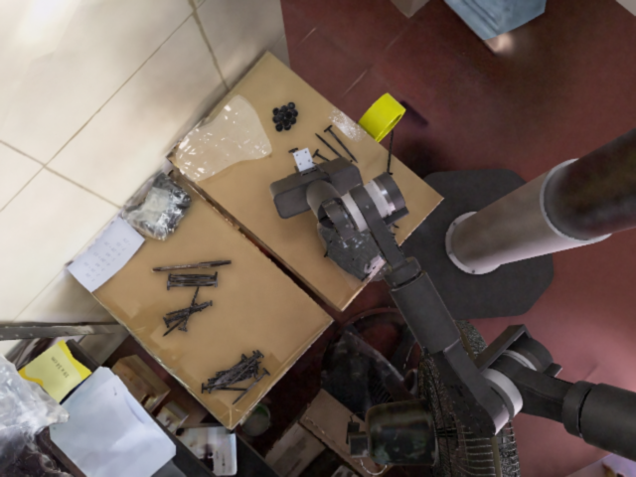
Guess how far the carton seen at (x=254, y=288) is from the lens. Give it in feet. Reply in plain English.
The carton seen at (x=254, y=288) is at a depth of 3.7ft.

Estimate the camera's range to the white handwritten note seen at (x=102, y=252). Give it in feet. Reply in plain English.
The estimated depth of the white handwritten note seen at (x=102, y=252) from the camera is 3.7ft.

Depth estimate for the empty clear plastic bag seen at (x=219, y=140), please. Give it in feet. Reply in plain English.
The camera is separated from the empty clear plastic bag seen at (x=219, y=140) by 3.6ft.

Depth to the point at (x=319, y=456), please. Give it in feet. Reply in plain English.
The point at (x=319, y=456) has a depth from the camera of 5.8ft.

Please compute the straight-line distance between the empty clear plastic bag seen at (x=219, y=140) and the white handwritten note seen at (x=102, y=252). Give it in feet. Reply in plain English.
Going straight from the empty clear plastic bag seen at (x=219, y=140) to the white handwritten note seen at (x=102, y=252) covers 1.0ft.

